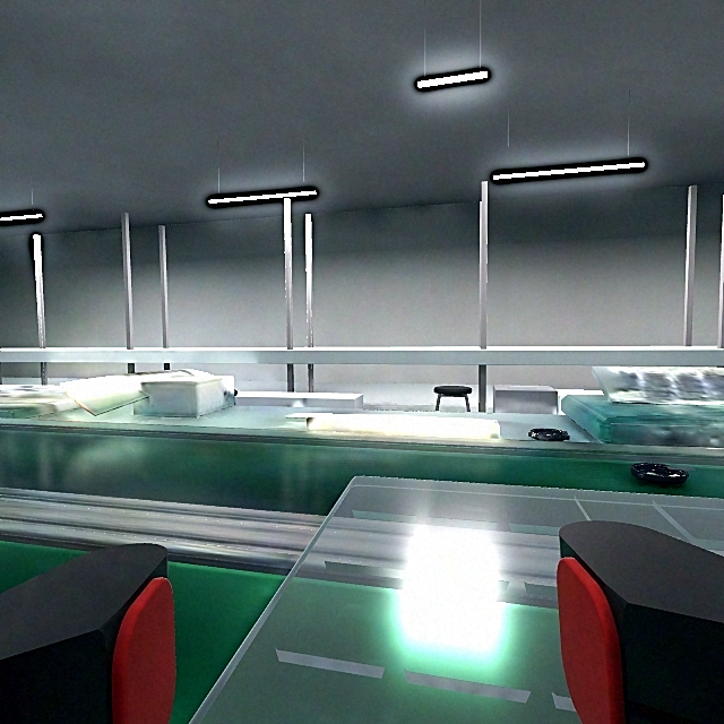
(1) Under 800 mm from the camera, the dark round housing at (672, 473)?
Solution: Yes
(2) Under 900 mm from the camera, point (380, 468)?
Solution: Yes
(3) Under 50 mm from the camera, point (705, 722)?
Solution: No
(4) Under 1700 mm from the camera, the white carton at (207, 395)?
Solution: Yes
(5) Under 50 mm from the camera, point (28, 720)?
Solution: No
(6) Under 170 mm from the camera, point (580, 578)?
Solution: Yes
(7) the depth at point (45, 673)? Use millimeters. Number only.
Solution: 76
